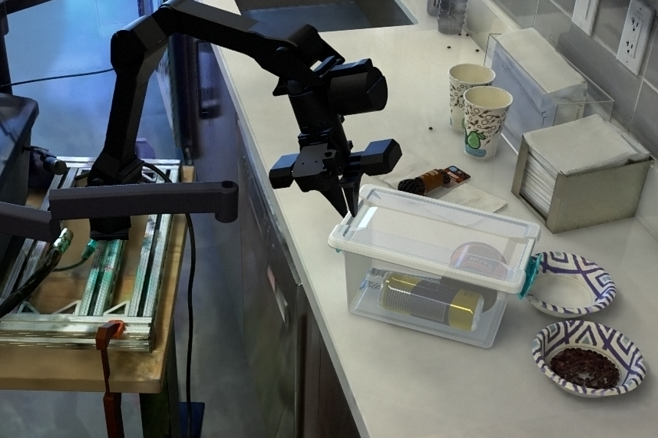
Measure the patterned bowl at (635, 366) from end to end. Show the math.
True span ≈ 14.9 cm
Endpoints: (534, 358), (644, 358)
Span in pixels = 644 - 534 = 110 px
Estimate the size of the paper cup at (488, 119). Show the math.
True span ≈ 13.4 cm
Endpoints: (488, 86), (488, 159)
Span in pixels = 159 - 86 = 73 px
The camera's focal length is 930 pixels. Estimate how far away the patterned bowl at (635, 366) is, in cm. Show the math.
Depth = focal length · true span / span in pixels = 930 · 14.9 / 110 = 126.0 cm
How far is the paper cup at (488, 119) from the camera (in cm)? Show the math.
Depth = focal length · true span / span in pixels = 930 · 13.4 / 73 = 170.7 cm
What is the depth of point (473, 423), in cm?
121.3
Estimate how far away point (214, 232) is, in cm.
295.9
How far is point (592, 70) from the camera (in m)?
1.699
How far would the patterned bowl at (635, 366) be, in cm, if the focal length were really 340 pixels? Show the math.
Depth = focal length · true span / span in pixels = 340 · 14.9 / 110 = 46.1 cm
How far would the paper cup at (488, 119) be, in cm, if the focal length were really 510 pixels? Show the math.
Depth = focal length · true span / span in pixels = 510 · 13.4 / 73 = 93.6 cm
